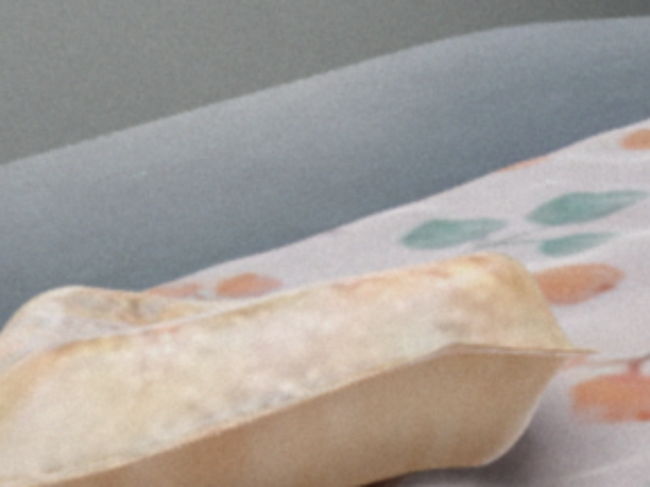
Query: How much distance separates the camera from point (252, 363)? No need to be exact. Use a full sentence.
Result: In this image, the depth of point (252, 363) is roughly 25 cm.
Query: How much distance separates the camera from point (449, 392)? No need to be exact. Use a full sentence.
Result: In this image, the depth of point (449, 392) is roughly 25 cm.
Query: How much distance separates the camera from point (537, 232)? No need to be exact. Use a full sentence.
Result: In this image, the depth of point (537, 232) is roughly 42 cm.
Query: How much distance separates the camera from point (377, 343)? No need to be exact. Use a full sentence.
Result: In this image, the depth of point (377, 343) is roughly 25 cm.
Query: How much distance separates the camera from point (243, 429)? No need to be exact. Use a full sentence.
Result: In this image, the depth of point (243, 429) is roughly 24 cm.
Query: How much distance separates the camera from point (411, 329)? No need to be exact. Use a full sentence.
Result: In this image, the depth of point (411, 329) is roughly 25 cm.
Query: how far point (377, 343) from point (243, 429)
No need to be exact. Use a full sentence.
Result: Measured point to point, point (377, 343) and point (243, 429) are 3 cm apart.
